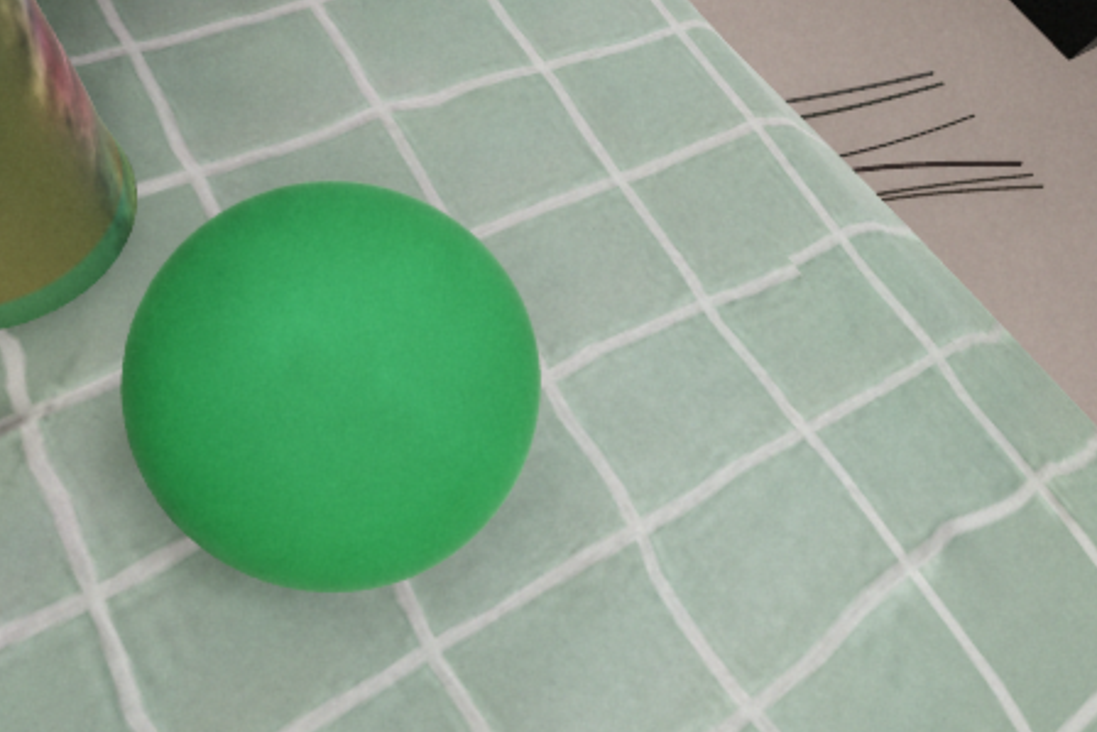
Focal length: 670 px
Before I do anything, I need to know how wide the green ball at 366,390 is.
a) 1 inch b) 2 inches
b)
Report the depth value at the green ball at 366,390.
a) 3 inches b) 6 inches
a)
